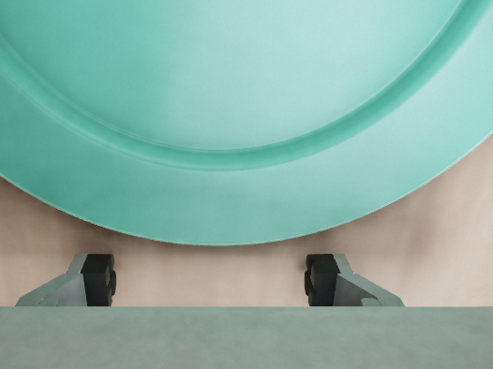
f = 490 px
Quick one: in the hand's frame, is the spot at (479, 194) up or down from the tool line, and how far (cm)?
up 3.0 cm
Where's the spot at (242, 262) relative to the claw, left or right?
right
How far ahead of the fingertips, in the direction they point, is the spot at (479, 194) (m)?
0.005 m
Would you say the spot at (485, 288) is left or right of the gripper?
right
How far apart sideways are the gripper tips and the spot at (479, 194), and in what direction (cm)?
right 10.6 cm
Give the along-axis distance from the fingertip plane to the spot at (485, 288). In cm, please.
0.5 cm
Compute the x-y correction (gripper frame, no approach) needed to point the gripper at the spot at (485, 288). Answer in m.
right 0.120 m, down 0.015 m
